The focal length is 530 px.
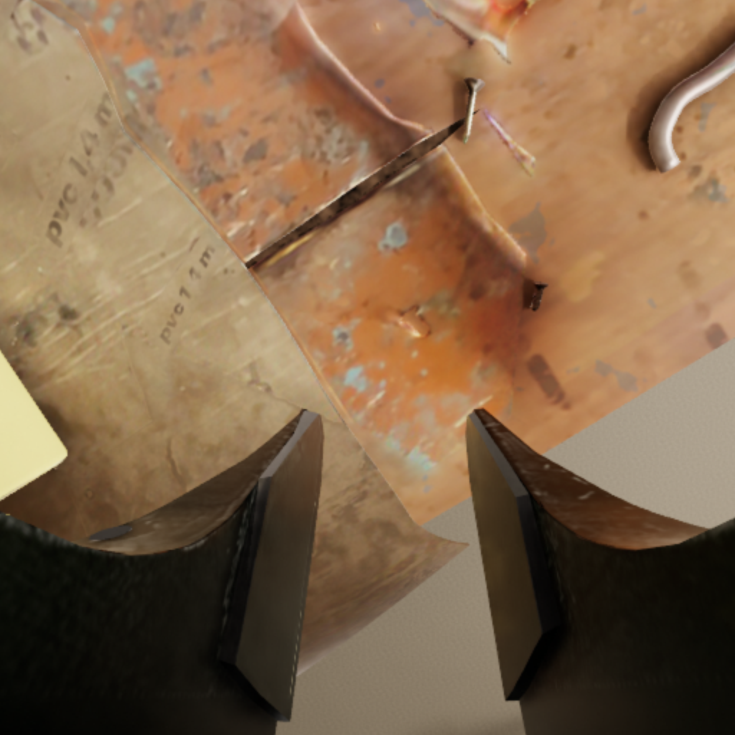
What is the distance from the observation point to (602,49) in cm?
22.8

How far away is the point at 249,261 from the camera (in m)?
0.250

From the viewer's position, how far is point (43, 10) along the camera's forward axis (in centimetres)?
21.9

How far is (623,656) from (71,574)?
52 mm

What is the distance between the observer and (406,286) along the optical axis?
25.1cm

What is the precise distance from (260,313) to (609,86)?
0.193m

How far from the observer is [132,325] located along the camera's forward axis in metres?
0.253

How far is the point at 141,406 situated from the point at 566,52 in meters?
0.257

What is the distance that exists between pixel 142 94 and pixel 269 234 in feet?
0.266

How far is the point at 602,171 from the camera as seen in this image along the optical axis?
9.46 inches

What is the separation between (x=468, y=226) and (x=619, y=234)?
0.240 ft

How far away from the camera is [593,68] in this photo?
0.230m

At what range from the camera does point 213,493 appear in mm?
92

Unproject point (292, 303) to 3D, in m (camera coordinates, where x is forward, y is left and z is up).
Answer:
(0.253, 0.035, 0.033)

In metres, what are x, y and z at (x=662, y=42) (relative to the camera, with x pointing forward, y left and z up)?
(0.228, -0.136, 0.151)

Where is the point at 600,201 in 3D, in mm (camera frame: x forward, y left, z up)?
(243, -111, 81)

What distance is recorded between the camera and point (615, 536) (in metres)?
0.064
